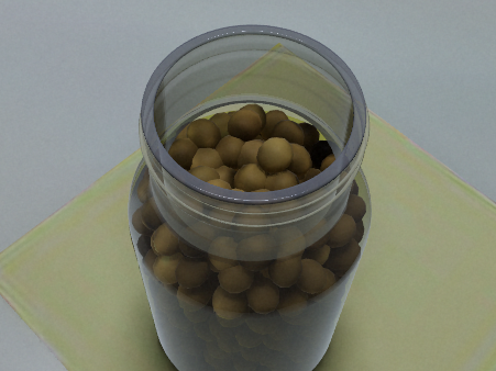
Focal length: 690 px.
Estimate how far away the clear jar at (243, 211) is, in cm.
12.7
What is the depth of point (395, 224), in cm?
19.8
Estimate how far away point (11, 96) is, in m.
0.221
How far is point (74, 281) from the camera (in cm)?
18.9
